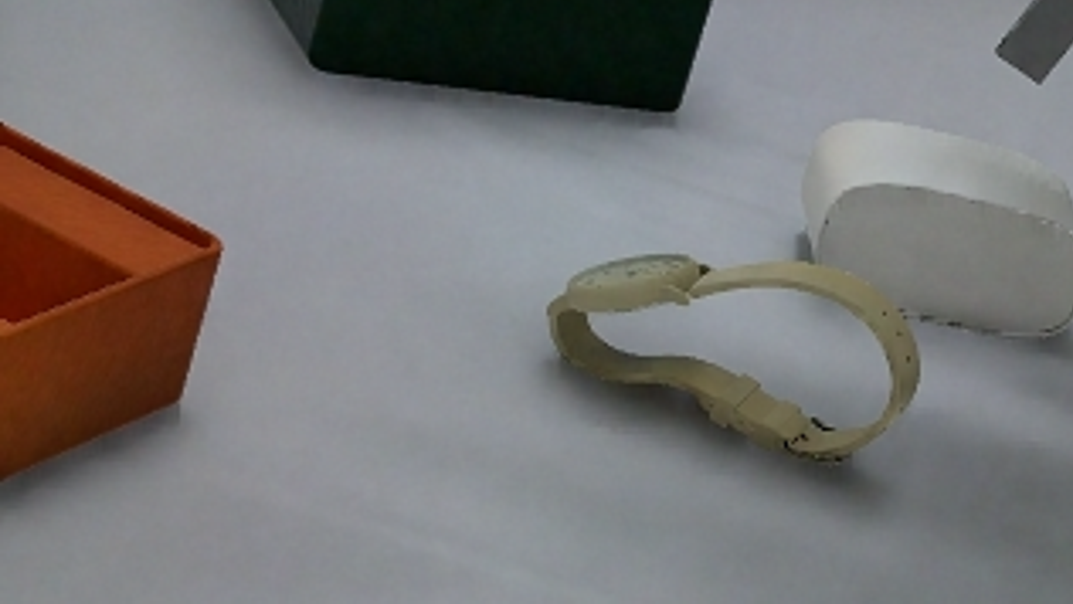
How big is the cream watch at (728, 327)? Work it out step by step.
Real size ≈ 8.2 cm
Endpoints: (590, 268), (909, 405)
Size in pixels = sqrt((909 - 590)^2 + (405 - 268)^2) = 347 px
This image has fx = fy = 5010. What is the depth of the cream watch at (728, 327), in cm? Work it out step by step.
Distance from the camera = focal length * real size / size in pixels = 5010 * 8.2 / 347 = 118.4 cm
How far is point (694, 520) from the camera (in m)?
1.108
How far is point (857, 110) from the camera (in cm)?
138.7
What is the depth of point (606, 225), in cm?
125.6
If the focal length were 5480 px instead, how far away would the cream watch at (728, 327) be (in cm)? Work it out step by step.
Distance from the camera = focal length * real size / size in pixels = 5480 * 8.2 / 347 = 129.5 cm
